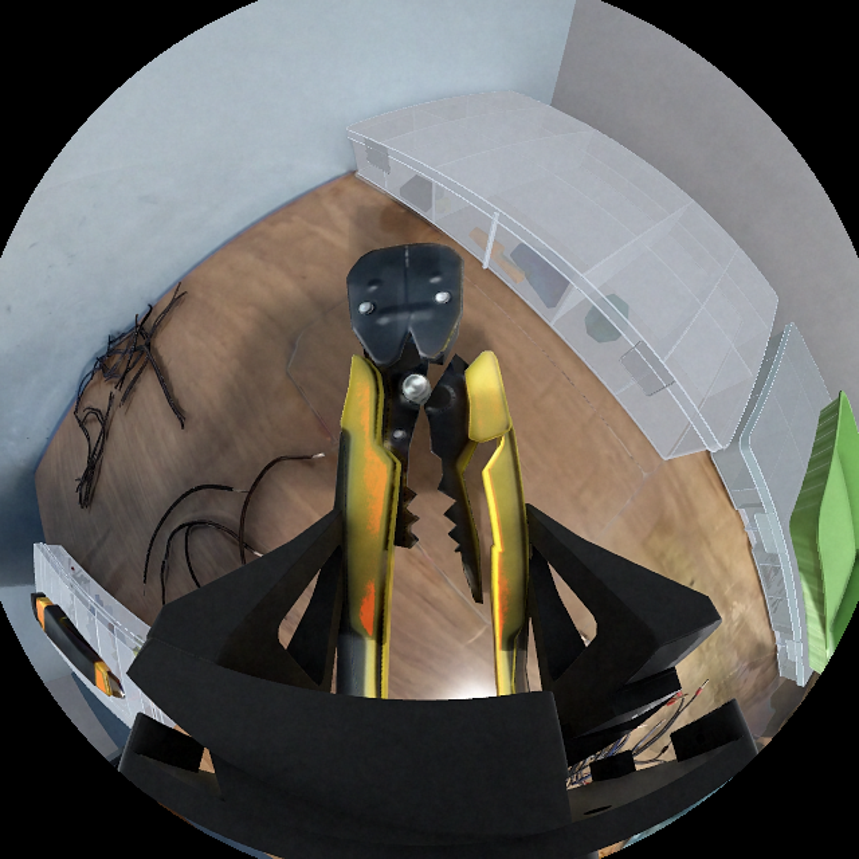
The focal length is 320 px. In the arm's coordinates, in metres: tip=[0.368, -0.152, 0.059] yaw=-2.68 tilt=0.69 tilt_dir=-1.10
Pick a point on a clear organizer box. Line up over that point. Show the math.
Clear organizer box: at (549, 207)
Going straight down, the gripper lands at: (433, 513)
Gap right in the image ≈ 0.071 m
Gap up in the image ≈ 0.170 m
Image right, in the arm's axes = (cos(yaw), sin(yaw)) = (cos(-2.68), sin(-2.68)) = (-0.895, -0.445)
Image up, in the arm's axes = (-sin(yaw), cos(yaw)) = (0.445, -0.895)
Move = gap right × image right + gap up × image up = 0.071 × (-0.895, -0.445) + 0.170 × (0.445, -0.895) = (0.012, -0.184) m
New position = tip + move = (0.368, -0.152) + (0.012, -0.184) = (0.380, -0.336) m
Distance to move = √(0.012² + (-0.184)²) = 0.184 m
Lined up before the move (within 0.02 m)? 0.184 ≥ 0.02, so no
